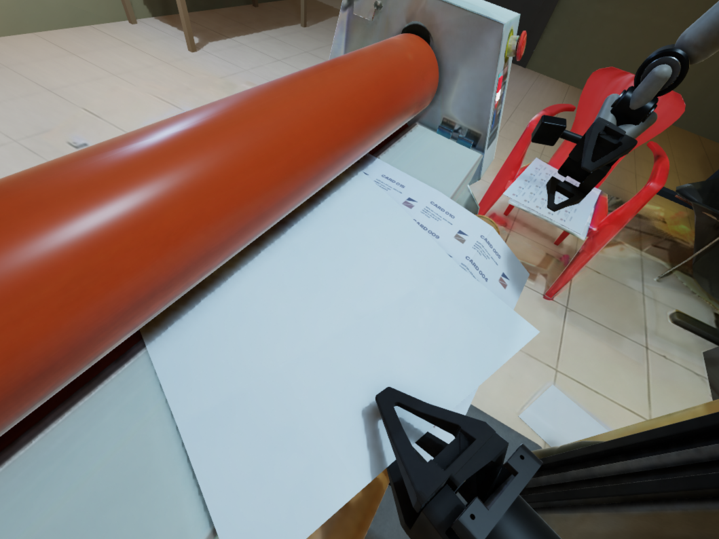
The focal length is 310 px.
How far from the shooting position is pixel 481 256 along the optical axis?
423mm

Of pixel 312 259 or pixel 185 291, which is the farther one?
pixel 312 259

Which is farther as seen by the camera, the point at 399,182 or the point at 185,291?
the point at 399,182

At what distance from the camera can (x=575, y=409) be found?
45.82 inches

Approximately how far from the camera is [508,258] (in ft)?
1.49

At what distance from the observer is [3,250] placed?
6.84 inches

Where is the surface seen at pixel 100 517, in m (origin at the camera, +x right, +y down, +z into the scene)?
(-0.165, 0.160, 0.195)

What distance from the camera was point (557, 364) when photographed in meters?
1.29

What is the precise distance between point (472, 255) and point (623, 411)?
136.9cm

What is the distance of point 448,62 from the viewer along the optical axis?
0.55 m

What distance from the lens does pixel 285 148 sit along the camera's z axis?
305 millimetres

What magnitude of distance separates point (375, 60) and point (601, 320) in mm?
1708

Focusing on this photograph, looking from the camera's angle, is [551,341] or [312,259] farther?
[551,341]

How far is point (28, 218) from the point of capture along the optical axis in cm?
18.5

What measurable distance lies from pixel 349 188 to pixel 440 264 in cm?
17.2

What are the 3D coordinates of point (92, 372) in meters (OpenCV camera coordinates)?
(-0.217, 0.086, 0.258)

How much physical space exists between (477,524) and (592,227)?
1.51 meters

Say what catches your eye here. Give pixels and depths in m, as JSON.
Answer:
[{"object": "orange laminator roller", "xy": [28, 233], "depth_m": 0.182}, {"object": "red plastic chair", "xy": [595, 236], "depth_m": 1.301}]
